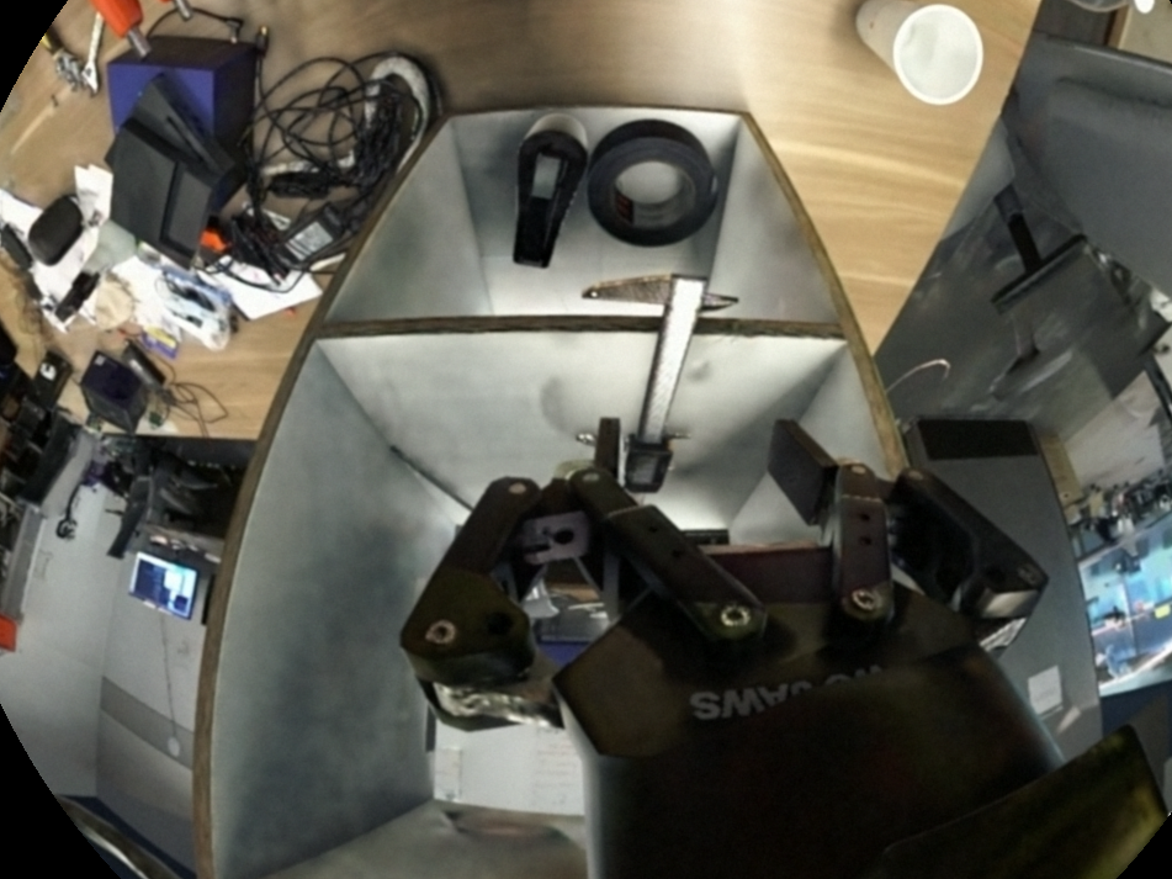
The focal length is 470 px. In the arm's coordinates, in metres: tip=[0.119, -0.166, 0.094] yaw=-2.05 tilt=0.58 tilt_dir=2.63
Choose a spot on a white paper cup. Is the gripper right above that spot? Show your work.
White paper cup: at (952, 62)
Where the gripper would land: (681, 309)
Error right in the picture ~ 0.256 m
Error up in the picture ~ 0.105 m
Picture right, in the arm's axes = (cos(yaw), sin(yaw)) = (cos(-2.05), sin(-2.05)) = (-0.461, -0.887)
Picture up, in the arm's axes = (-sin(yaw), cos(yaw)) = (0.887, -0.461)
Move = error right * picture right + error up * picture up = 0.256 * (-0.461, -0.887) + 0.105 * (0.887, -0.461) = (-0.025, -0.275) m
New position = tip + move = (0.119, -0.166) + (-0.025, -0.275) = (0.094, -0.441) m
Distance to move = sqrt((-0.025)**2 + (-0.275)**2) = 0.276 m
Lined up (within 0.02 m)? 0.276 >= 0.02, so no
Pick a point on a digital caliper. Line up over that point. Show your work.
Digital caliper: at (675, 332)
Where the gripper would land: (681, 309)
Error right in the picture ~ 0.000 m
Error up in the picture ~ -0.015 m
Picture right, in the arm's axes = (cos(yaw), sin(yaw)) = (cos(-2.05), sin(-2.05)) = (-0.461, -0.887)
Picture up, in the arm's axes = (-sin(yaw), cos(yaw)) = (0.887, -0.461)
Move = error right * picture right + error up * picture up = 0.000 * (-0.461, -0.887) + (-0.015) * (0.887, -0.461) = (-0.013, 0.007) m
New position = tip + move = (0.119, -0.166) + (-0.013, 0.007) = (0.106, -0.159) m
Distance to move = sqrt((-0.013)**2 + 0.007**2) = 0.015 m
Already lined up (within 0.02 m)? 0.015 < 0.02, so yes
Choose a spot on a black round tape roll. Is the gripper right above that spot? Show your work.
Black round tape roll: at (638, 222)
Where the gripper would land: (681, 309)
Error right in the picture ~ -0.004 m
Error up in the picture ~ -0.129 m, after correcting for the viewing angle (in raw pixels, the point is above the landing spot)
Picture right, in the arm's axes = (cos(yaw), sin(yaw)) = (cos(-2.05), sin(-2.05)) = (-0.461, -0.887)
Picture up, in the arm's axes = (-sin(yaw), cos(yaw)) = (0.887, -0.461)
Move = error right * picture right + error up * picture up = -0.004 * (-0.461, -0.887) + (-0.129) * (0.887, -0.461) = (-0.113, 0.063) m
New position = tip + move = (0.119, -0.166) + (-0.113, 0.063) = (0.006, -0.103) m
Distance to move = sqrt((-0.113)**2 + 0.063**2) = 0.129 m
Lined up (within 0.02 m)? 0.129 >= 0.02, so no
